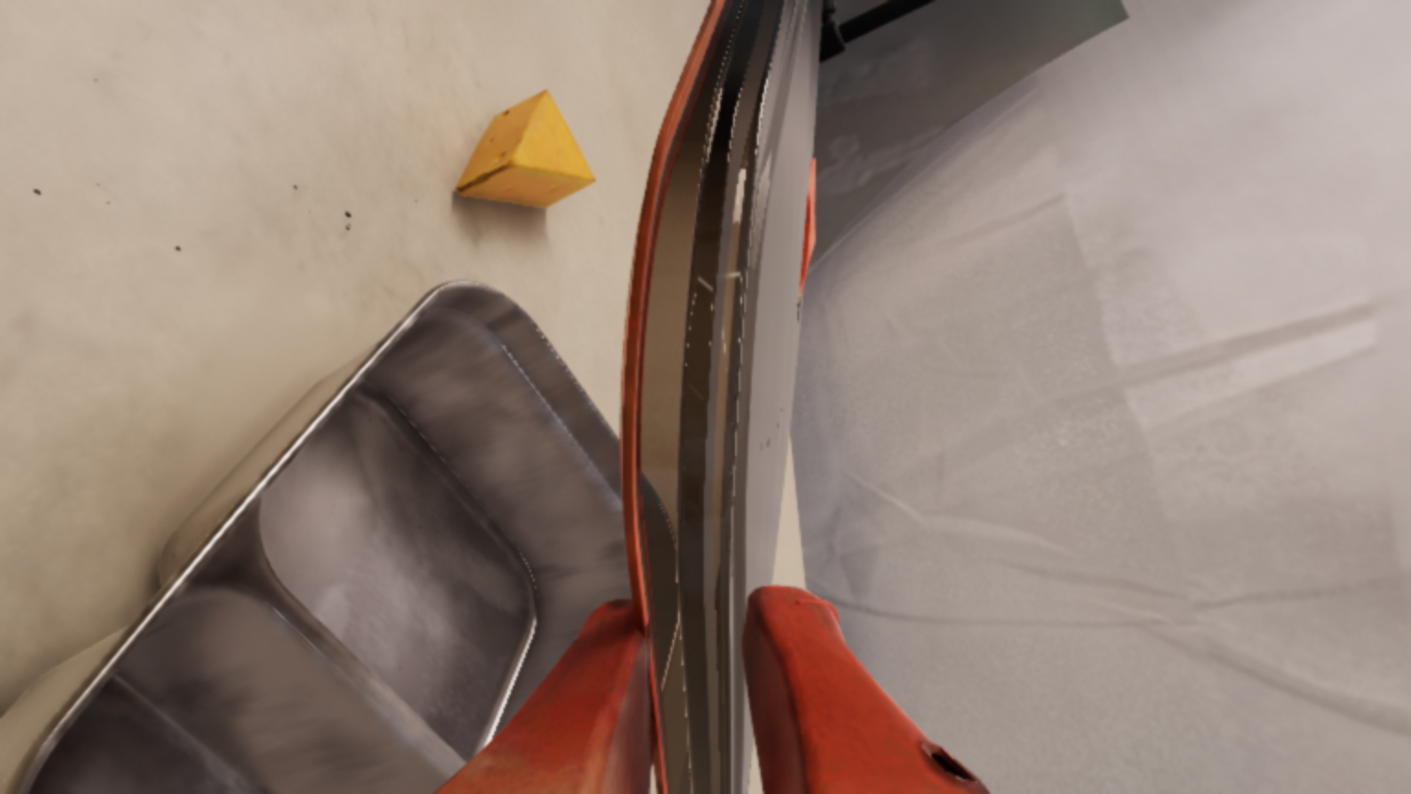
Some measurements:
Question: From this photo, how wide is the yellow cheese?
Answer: about 47 mm

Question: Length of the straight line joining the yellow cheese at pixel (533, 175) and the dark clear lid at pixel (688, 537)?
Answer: about 348 mm

